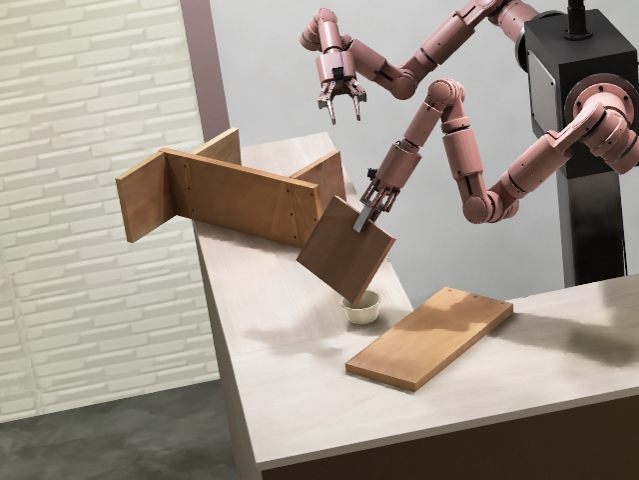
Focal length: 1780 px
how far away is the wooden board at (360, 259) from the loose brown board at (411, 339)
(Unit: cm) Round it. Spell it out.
twenty centimetres

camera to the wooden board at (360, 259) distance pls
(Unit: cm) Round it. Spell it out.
three hundred seventy-nine centimetres

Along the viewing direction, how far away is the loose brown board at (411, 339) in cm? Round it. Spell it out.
three hundred eighty centimetres

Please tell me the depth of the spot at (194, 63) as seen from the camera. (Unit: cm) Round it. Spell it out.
five hundred fifty-one centimetres

